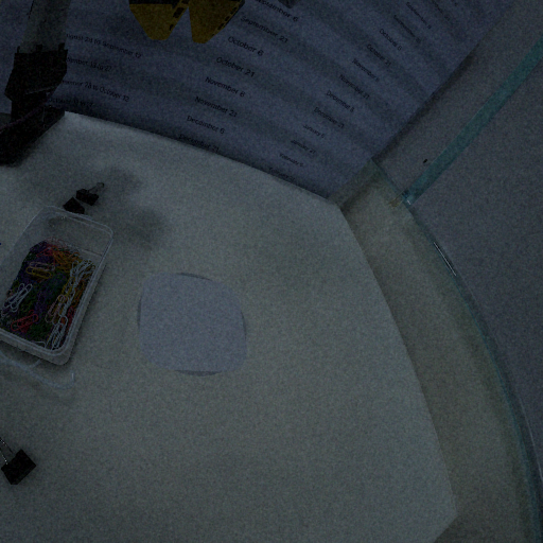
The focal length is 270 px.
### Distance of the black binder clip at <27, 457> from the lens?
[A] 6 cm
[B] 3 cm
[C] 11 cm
[C]

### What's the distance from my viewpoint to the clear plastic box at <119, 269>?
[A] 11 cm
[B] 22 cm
[B]

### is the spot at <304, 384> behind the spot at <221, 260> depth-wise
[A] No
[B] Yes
[A]

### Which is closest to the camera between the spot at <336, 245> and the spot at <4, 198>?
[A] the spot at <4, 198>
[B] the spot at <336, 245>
[A]

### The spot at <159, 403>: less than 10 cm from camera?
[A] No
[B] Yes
[A]

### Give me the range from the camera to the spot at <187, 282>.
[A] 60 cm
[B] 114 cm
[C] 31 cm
[C]

